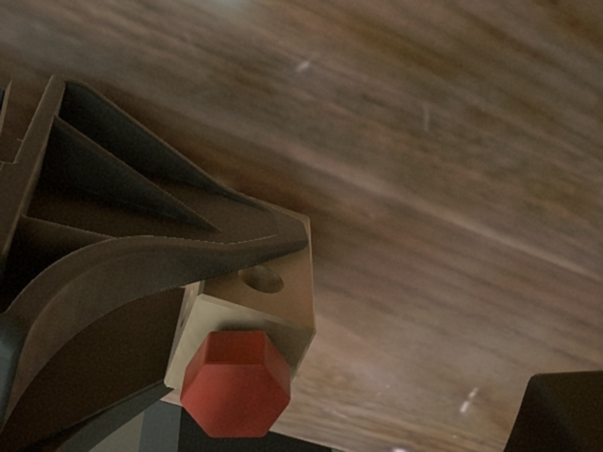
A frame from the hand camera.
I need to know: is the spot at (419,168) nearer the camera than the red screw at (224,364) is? no
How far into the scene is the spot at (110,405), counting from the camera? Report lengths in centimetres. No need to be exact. 17 cm
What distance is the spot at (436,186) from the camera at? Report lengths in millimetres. 225 mm
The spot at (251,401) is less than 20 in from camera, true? yes
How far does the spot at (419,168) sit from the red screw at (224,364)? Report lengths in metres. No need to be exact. 0.10 m
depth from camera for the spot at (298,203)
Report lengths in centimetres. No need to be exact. 22 cm
